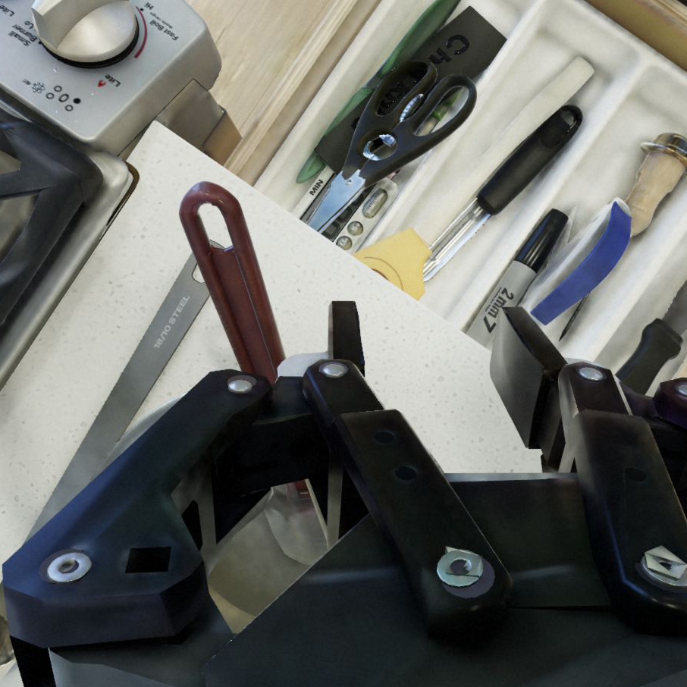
Query: Do you think the red handled utensil seen at (250, 303) or the black scissors seen at (343, 194) is closer to the camera?
Result: The red handled utensil
Query: camera to the cast iron stove grate seen at (40, 157) distance pls
[millimetres]
Result: 320 mm
Query: What's the camera's distance to the green knife seen at (408, 42), in millimetres?
Result: 499 mm
Query: What's the depth of the yellow spatula seen at (404, 265) in this frame, in millimetres?
Result: 460 mm
Query: Which is the more distant of pixel (615, 384) and the range knob seen at (80, 17)?
Result: The range knob seen at (80, 17)
Query: What's farther from the viewpoint: pixel (222, 38) or pixel (637, 522)?
Result: Pixel (222, 38)
